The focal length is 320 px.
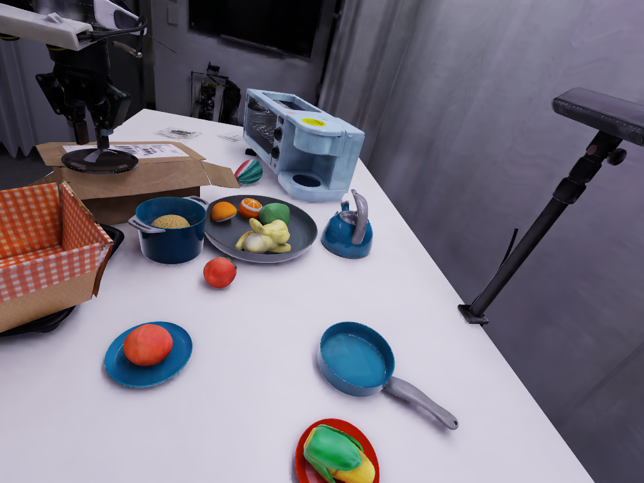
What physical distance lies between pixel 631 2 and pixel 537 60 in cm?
25.9

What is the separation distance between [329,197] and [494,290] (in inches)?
19.76

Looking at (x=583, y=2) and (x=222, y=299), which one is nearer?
(x=222, y=299)

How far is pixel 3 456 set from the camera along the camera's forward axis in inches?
11.81

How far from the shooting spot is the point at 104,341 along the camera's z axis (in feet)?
1.375

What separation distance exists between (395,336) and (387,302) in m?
0.085

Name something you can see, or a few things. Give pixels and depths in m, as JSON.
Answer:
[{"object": "glass lid", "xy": [97, 163], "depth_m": 0.534}, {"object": "reddish-orange toy", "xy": [157, 345], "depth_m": 0.386}, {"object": "round red toy", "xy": [221, 273], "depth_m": 0.522}, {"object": "light blue toaster oven", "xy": [292, 144], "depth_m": 0.915}, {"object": "blue frying pan", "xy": [365, 360], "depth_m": 0.485}]

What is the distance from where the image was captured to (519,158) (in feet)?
3.617

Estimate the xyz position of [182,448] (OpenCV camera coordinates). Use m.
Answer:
(-0.149, 0.220, 0.338)

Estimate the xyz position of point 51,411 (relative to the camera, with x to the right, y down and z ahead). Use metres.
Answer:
(-0.289, 0.182, 0.339)

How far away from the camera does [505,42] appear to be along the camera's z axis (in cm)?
116.7

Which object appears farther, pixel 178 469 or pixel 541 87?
pixel 541 87

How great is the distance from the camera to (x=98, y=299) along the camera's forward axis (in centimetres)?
47.3

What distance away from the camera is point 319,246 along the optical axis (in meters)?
0.727

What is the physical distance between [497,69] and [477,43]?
0.210m

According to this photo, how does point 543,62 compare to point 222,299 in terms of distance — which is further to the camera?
point 543,62

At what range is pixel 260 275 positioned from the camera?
1.966ft

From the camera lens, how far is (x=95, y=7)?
1.411ft
